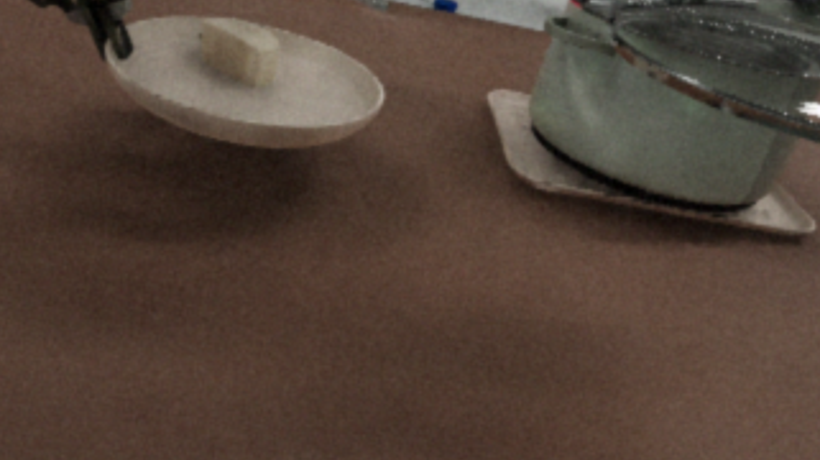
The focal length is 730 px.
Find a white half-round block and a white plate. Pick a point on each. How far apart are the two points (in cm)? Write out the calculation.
White half-round block: pixel (220, 42), depth ≈ 55.9 cm
White plate: pixel (297, 116), depth ≈ 54.2 cm
Gap across the image ≈ 8.6 cm
Depth gap = 55.9 - 54.2 = 1.7 cm
Straight-line distance = sqrt(gap across the image^2 + depth gap^2) = sqrt(8.6^2 + 1.7^2) = 8.8 cm
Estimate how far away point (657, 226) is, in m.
0.655
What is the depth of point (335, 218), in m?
0.545
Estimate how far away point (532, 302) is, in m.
0.511
